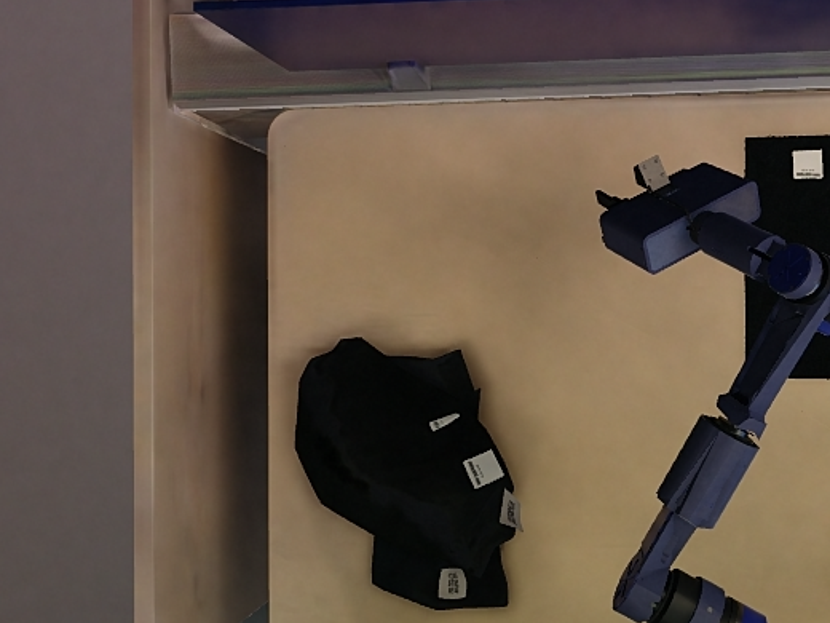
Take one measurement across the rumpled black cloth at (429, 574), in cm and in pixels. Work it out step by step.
True size ~ 17.6 cm
Endpoints: (371, 570), (505, 580)
Size in the image = sqrt((505 - 371)**2 + (580 - 570)**2) = 134 px
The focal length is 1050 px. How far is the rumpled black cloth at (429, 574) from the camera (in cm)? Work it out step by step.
Depth = focal length * true size / size in the image = 1050 * 17.6 / 134 = 137.9 cm
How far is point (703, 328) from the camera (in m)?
1.35
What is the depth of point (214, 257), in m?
1.54
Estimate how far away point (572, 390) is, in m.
1.37
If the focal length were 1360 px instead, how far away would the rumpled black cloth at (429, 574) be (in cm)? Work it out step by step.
Depth = focal length * true size / size in the image = 1360 * 17.6 / 134 = 178.6 cm
